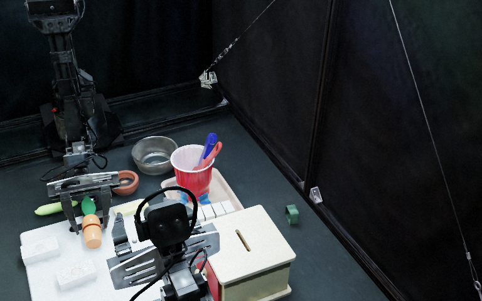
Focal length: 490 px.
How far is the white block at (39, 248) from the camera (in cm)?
105.3
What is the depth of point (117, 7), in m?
1.360
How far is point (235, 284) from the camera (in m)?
0.881
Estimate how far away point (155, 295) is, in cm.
95.0
